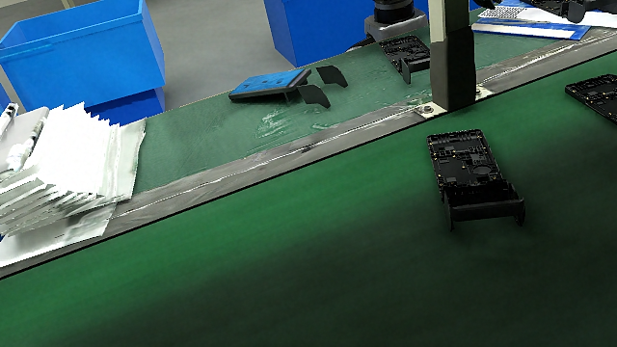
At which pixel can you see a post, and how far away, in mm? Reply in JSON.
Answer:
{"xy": [449, 77], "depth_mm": 751}

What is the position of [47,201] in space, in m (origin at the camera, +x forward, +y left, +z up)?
(0.672, 0.338, -0.037)

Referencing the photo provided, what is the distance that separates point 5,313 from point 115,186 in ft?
0.740

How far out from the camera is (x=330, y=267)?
569mm

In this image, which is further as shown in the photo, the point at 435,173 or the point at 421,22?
the point at 421,22

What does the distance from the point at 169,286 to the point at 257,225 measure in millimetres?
131

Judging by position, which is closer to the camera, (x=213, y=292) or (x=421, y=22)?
(x=213, y=292)

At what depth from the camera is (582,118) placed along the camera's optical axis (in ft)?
2.340

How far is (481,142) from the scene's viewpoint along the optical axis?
27.74 inches

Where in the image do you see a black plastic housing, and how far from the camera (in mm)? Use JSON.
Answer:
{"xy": [457, 170], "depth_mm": 659}

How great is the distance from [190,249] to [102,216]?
0.170m

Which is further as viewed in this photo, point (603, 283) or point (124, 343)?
point (124, 343)

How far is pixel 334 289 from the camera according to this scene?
1.775ft

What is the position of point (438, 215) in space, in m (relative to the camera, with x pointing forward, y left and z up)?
(0.605, -0.151, -0.049)

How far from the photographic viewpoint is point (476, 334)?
0.465m

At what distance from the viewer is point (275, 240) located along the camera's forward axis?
0.623 meters

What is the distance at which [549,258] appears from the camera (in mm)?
521

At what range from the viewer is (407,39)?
1.040 metres

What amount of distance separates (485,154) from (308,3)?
7.557ft
